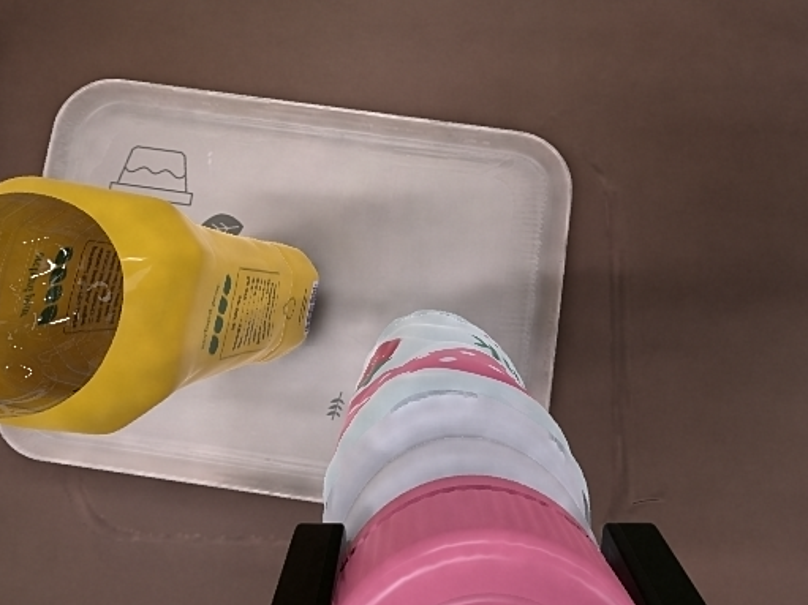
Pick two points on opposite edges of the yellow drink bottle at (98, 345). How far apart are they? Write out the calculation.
Actual size ≈ 5.9 cm
Endpoints: (84, 434), (124, 191)
Size in pixels = √((124 - 84)² + (434 - 191)²) = 246 px
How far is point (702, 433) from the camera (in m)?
0.28
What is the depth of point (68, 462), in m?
0.26
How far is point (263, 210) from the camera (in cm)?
28.8
